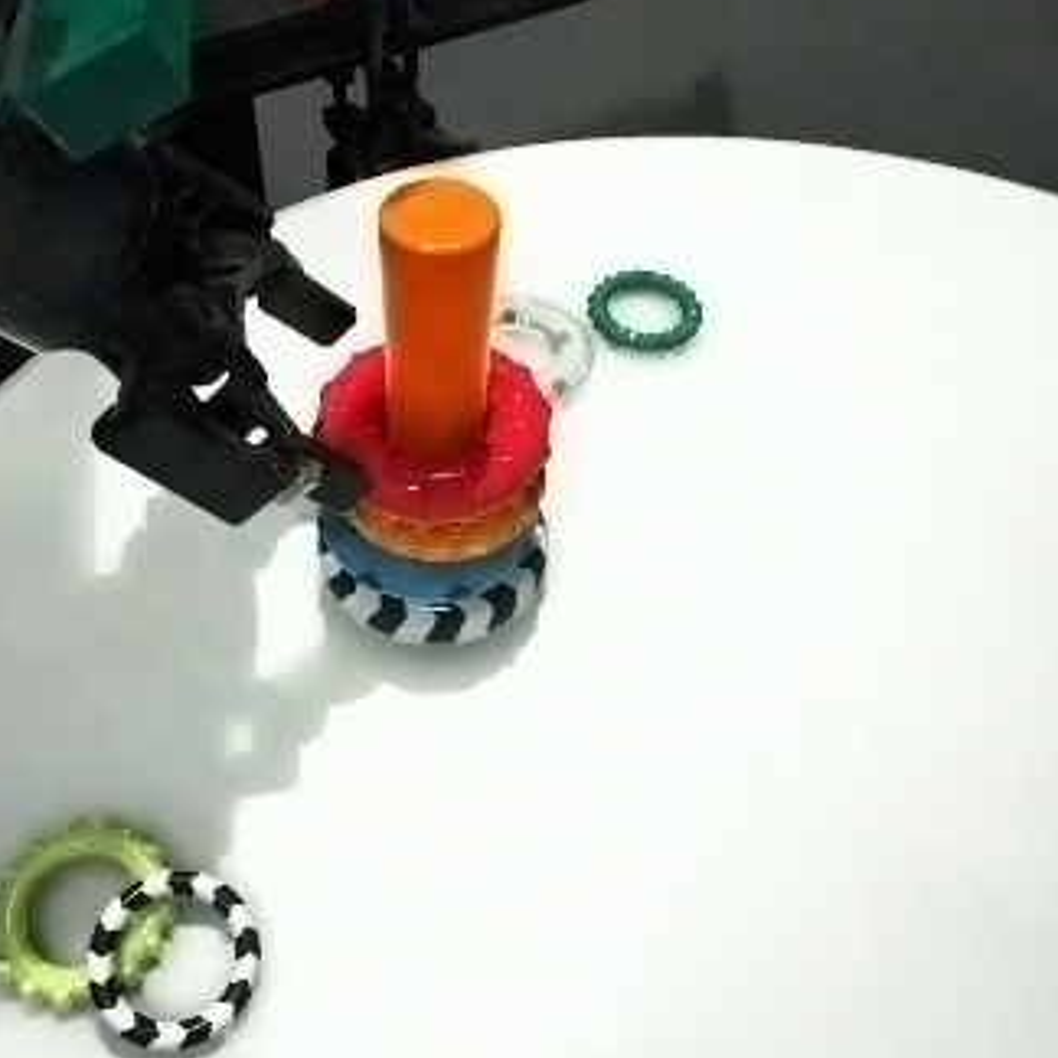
Q: From this vantage point, how far off is the orange stand at [448, 337]? Measure in millimeters. Leave out the unit.
A: 363
Q: Before the grasp: does the green ring at [615, 328] fit within a 90 mm grip aperture? Reply YES or NO.
A: YES.
Q: What is the depth value of the green ring at [615, 328]? Measure in millimeters. Leave out the unit.
A: 580
Q: distance from camera to the yellow-green ring at [96, 844]? Measure in millimeters. Leave out the unit.
A: 404
Q: How much distance lies between the yellow-green ring at [96, 844] and the orange stand at [448, 337], point to point? Measure in millimeters. Leave out the unit.
A: 230
